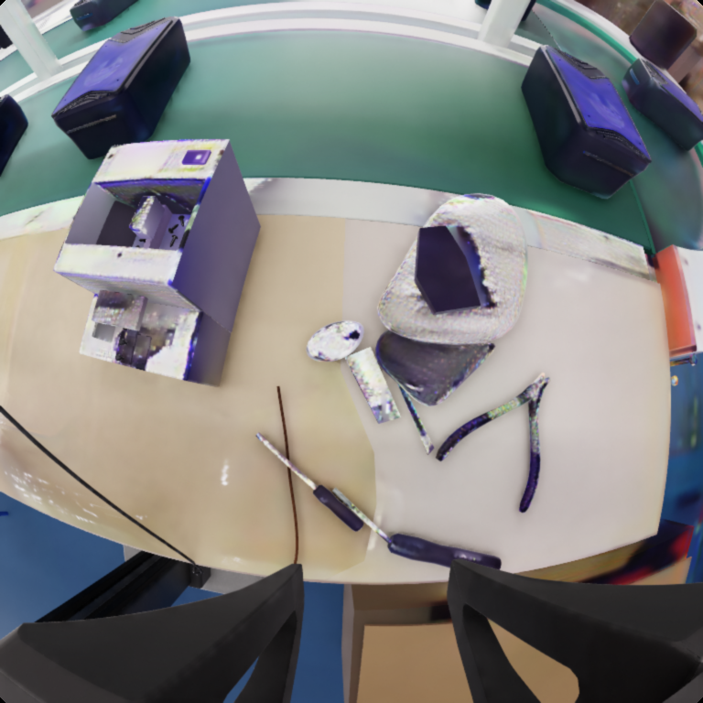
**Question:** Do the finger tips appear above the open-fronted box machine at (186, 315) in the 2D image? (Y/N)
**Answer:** N

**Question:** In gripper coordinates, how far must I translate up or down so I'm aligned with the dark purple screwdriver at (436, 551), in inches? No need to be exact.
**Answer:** 4 in down

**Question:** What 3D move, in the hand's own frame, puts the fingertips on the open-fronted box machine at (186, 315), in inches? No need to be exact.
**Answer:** 5 in to the left, then 4 in up, then 6 in forward

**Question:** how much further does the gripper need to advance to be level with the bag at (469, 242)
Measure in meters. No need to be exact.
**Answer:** 0.20 m

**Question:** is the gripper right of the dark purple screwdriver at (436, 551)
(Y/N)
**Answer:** N

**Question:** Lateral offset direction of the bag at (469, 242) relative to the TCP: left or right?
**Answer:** Right

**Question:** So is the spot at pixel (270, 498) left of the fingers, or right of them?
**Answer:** Left

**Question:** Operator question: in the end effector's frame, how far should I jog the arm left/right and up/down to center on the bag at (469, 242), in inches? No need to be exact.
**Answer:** 4 in to the right, then 7 in up

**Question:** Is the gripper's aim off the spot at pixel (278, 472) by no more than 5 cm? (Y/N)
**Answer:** N

